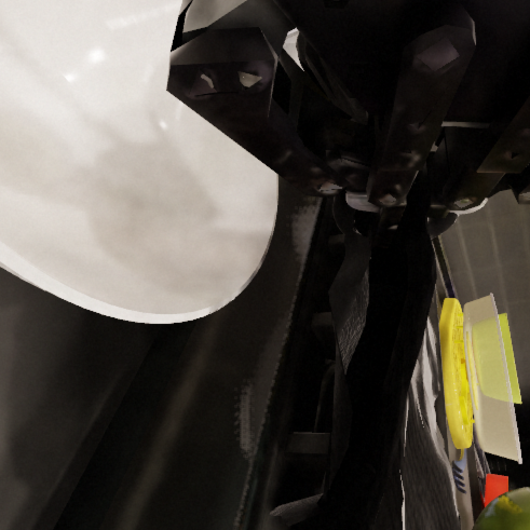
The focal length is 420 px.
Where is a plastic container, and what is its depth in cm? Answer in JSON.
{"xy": [490, 359], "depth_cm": 44.5}
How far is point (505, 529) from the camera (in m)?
0.344
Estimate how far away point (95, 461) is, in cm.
17.3
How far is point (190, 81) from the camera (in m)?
0.084
